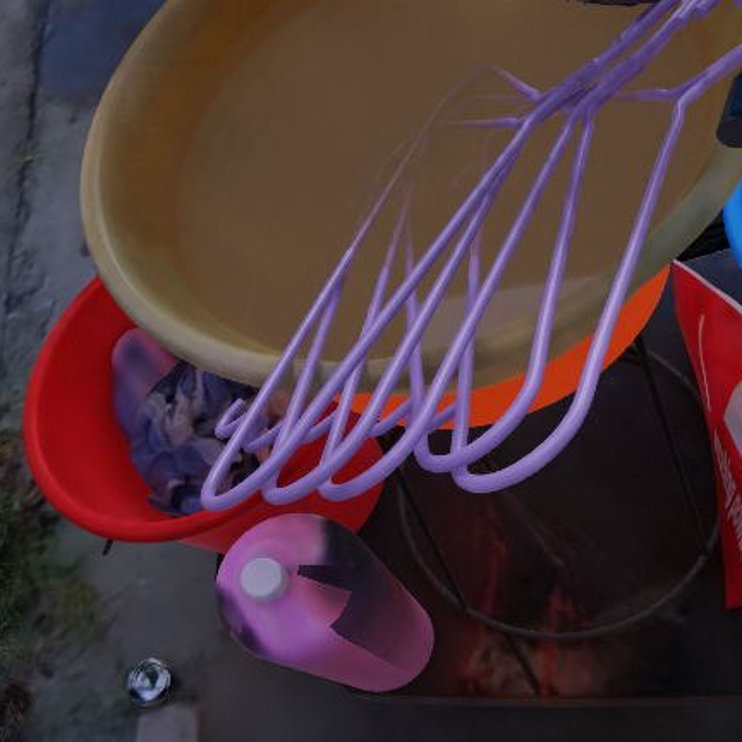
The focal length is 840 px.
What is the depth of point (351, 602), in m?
0.63
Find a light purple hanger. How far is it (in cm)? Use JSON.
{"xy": [270, 385], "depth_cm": 35.9}
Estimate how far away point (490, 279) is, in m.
0.32
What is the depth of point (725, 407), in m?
0.83
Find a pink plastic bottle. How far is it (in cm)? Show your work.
Location: (383, 650)
Opposite edges: (306, 671), (350, 529)
Span in pixels = √((350 − 306)² + (671 − 529)²) = 149 px
True span ≈ 11.9 cm
Distance = focal length × true span / span in pixels = 840 × 11.9 / 149 = 67.1 cm
